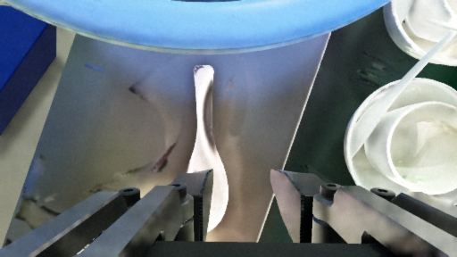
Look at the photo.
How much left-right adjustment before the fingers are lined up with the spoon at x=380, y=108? Probably 11.5 centimeters right.
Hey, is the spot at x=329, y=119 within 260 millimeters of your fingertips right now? yes
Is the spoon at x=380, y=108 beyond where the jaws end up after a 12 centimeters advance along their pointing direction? no
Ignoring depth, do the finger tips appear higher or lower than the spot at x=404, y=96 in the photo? In the photo, the finger tips appear lower than the spot at x=404, y=96.
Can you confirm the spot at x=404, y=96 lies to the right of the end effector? yes
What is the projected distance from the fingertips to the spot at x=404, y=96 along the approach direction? 9.3 centimeters in the pointing direction.
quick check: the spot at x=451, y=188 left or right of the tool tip It's right for the spot at x=451, y=188.
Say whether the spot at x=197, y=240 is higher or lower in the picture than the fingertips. The spot at x=197, y=240 is lower in the picture.
